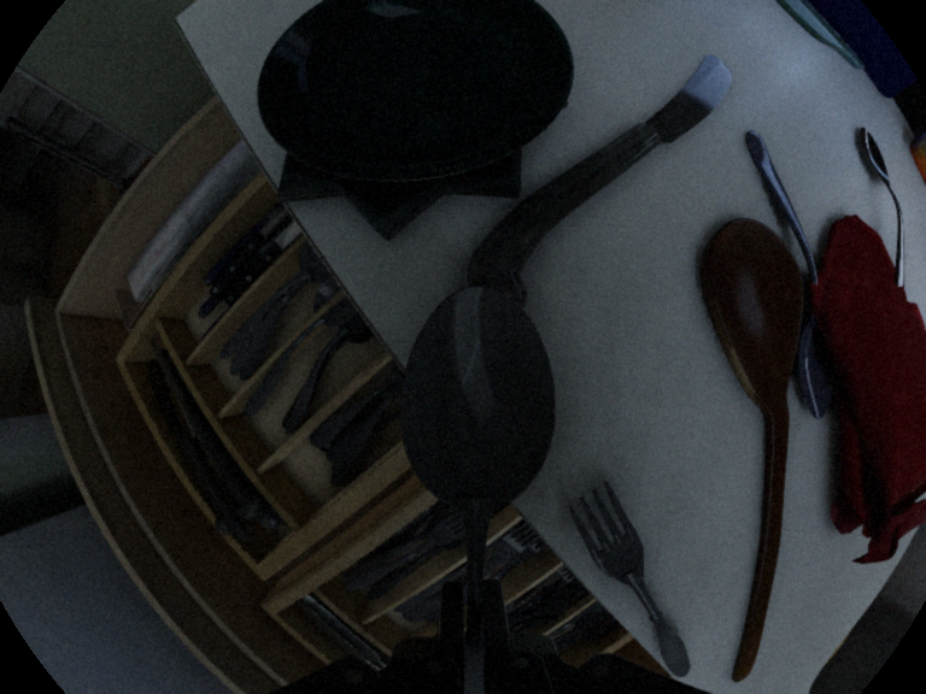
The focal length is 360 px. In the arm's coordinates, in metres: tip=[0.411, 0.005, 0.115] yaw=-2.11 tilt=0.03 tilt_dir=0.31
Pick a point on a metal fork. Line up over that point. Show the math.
Metal fork: at (611, 562)
Where the gripper would land: (471, 462)
Gap right in the picture ≈ 0.062 m
Gap up in the picture ≈ -0.006 m
Picture right, in the arm's axes = (cos(yaw), sin(yaw)) = (cos(-2.11), sin(-2.11)) = (-0.513, -0.858)
Picture up, in the arm's axes = (-sin(yaw), cos(yaw)) = (0.858, -0.513)
Move = gap right × picture right + gap up × picture up = 0.062 × (-0.513, -0.858) + (-0.006) × (0.858, -0.513) = (-0.037, -0.050) m
Goal = tip + move = (0.411, 0.005) + (-0.037, -0.050) = (0.374, -0.045) m
Distance to move = √((-0.037)² + (-0.050)²) = 0.062 m
Lined up before the move (within 0.02 m)? 0.062 ≥ 0.02, so no
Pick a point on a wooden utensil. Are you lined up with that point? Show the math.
Wooden utensil: at (750, 272)
Where the gripper would land: (471, 462)
Gap right in the picture ≈ 0.129 m
Gap up in the picture ≈ 0.123 m
Picture right, in the arm's axes = (cos(yaw), sin(yaw)) = (cos(-2.11), sin(-2.11)) = (-0.513, -0.858)
Picture up, in the arm's axes = (-sin(yaw), cos(yaw)) = (0.858, -0.513)
Move = gap right × picture right + gap up × picture up = 0.129 × (-0.513, -0.858) + 0.123 × (0.858, -0.513) = (0.039, -0.174) m
Goal = tip + move = (0.411, 0.005) + (0.039, -0.174) = (0.450, -0.169) m
Distance to move = √(0.039² + (-0.174)²) = 0.178 m
Lined up (within 0.02 m)? 0.178 ≥ 0.02, so no
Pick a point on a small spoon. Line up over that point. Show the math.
Small spoon: at (816, 389)
Where the gripper would land: (471, 462)
Gap right in the picture ≈ 0.188 m
Gap up in the picture ≈ 0.065 m
Picture right, in the arm's axes = (cos(yaw), sin(yaw)) = (cos(-2.11), sin(-2.11)) = (-0.513, -0.858)
Picture up, in the arm's axes = (-sin(yaw), cos(yaw)) = (0.858, -0.513)
Move = gap right × picture right + gap up × picture up = 0.188 × (-0.513, -0.858) + 0.065 × (0.858, -0.513) = (-0.041, -0.195) m
Goal = tip + move = (0.411, 0.005) + (-0.041, -0.195) = (0.370, -0.190) m
Distance to move = √((-0.041)² + (-0.195)²) = 0.199 m
Lined up before the move (within 0.02 m)? 0.199 ≥ 0.02, so no
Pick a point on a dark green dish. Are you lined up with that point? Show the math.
Dark green dish: at (400, 124)
Where the gripper would land: (471, 462)
Gap right in the picture ≈ -0.029 m
Gap up in the picture ≈ 0.179 m
Picture right, in the arm's axes = (cos(yaw), sin(yaw)) = (cos(-2.11), sin(-2.11)) = (-0.513, -0.858)
Picture up, in the arm's axes = (-sin(yaw), cos(yaw)) = (0.858, -0.513)
Move = gap right × picture right + gap up × picture up = -0.029 × (-0.513, -0.858) + 0.179 × (0.858, -0.513) = (0.168, -0.067) m
Goal = tip + move = (0.411, 0.005) + (0.168, -0.067) = (0.579, -0.062) m
Distance to move = √(0.168² + (-0.067)²) = 0.181 m
Lined up (within 0.02 m)? 0.181 ≥ 0.02, so no
